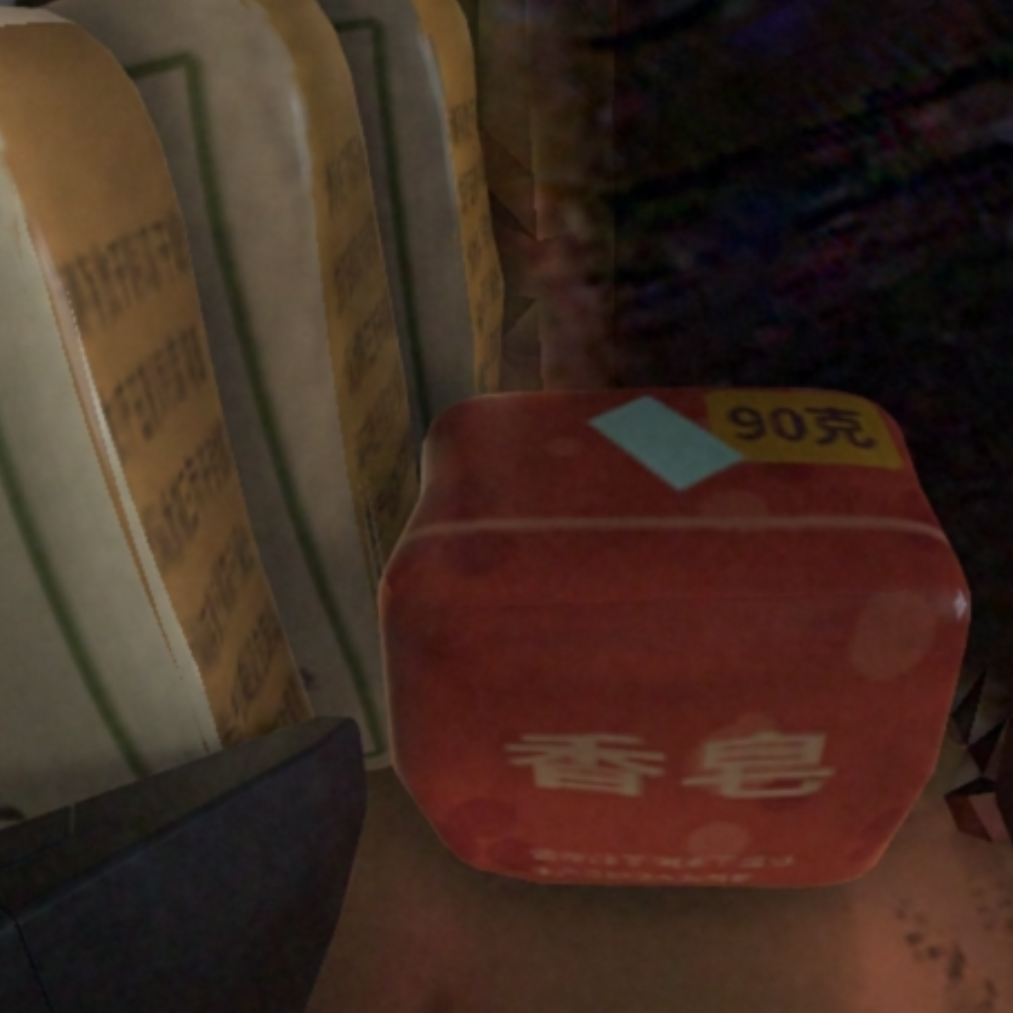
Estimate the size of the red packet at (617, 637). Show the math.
Actual size ≈ 6.2 cm
Endpoints: (380, 637), (966, 637)
Size in the image = 966 − 380 = 586 px
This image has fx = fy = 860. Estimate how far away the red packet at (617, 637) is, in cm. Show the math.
Distance = focal length × actual size / size in the image = 860 × 6.2 / 586 = 9.1 cm
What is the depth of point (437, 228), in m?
0.11
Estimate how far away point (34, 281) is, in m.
0.05
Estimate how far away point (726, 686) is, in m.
0.09
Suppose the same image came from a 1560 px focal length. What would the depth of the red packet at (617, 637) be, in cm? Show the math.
Distance = focal length × actual size / size in the image = 1560 × 6.2 / 586 = 16.5 cm
